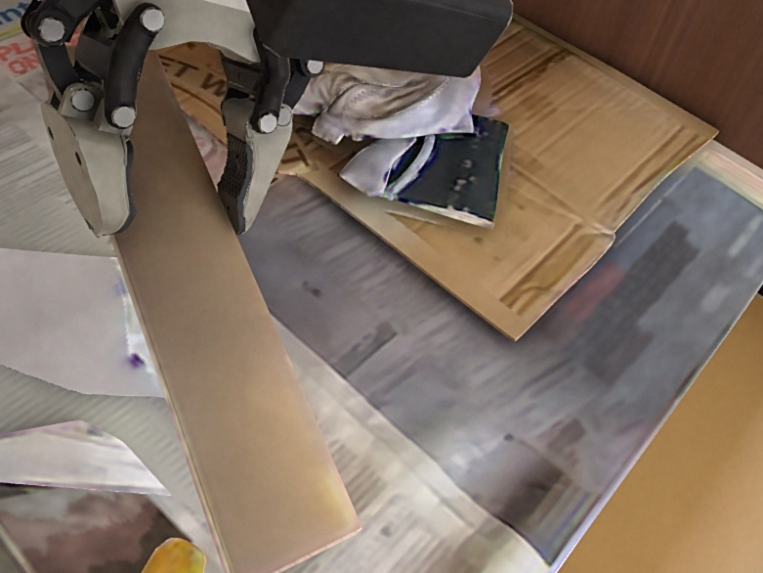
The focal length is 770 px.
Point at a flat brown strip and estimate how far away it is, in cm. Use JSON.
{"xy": [268, 430], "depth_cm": 26.2}
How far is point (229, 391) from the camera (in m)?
0.265
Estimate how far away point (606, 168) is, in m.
0.494
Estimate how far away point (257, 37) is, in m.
0.273
